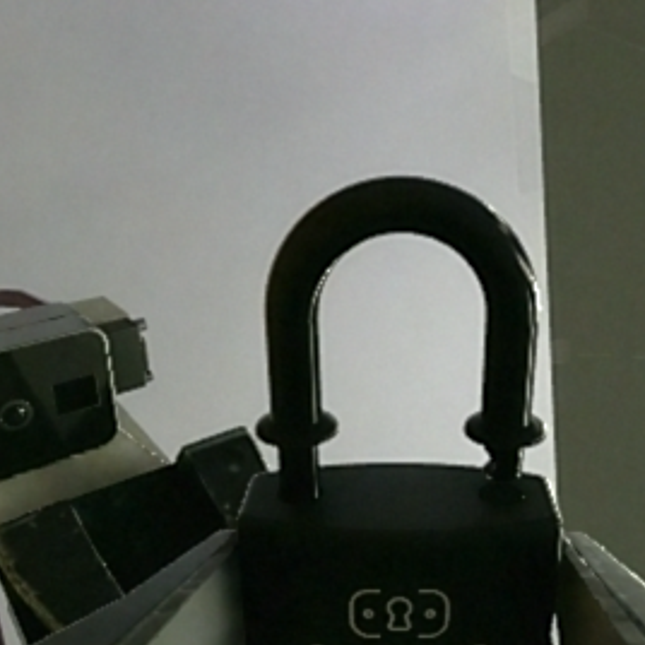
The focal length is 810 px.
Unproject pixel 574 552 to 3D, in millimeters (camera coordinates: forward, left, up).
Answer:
(124, -41, -37)

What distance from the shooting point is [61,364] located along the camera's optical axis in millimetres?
246

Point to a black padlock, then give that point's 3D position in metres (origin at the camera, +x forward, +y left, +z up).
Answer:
[410, 586], at (0.124, -0.014, -0.042)

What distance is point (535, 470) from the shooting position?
86.7cm

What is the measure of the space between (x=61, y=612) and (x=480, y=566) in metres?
0.12

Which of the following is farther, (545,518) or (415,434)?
(415,434)

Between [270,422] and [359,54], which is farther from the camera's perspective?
[359,54]

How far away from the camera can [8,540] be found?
21.4cm

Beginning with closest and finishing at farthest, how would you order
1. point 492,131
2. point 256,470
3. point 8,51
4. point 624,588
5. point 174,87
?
point 624,588 → point 256,470 → point 8,51 → point 174,87 → point 492,131

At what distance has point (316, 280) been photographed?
0.396 feet

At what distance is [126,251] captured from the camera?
686mm

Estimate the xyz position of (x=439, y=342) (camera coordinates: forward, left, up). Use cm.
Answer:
(82.5, -12.1, -2.2)

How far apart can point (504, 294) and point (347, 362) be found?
0.65 metres

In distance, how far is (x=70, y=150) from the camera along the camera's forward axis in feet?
2.22

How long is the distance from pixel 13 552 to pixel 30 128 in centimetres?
51.6

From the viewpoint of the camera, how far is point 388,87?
0.84m

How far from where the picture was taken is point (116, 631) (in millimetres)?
98

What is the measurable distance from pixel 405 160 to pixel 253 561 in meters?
0.74
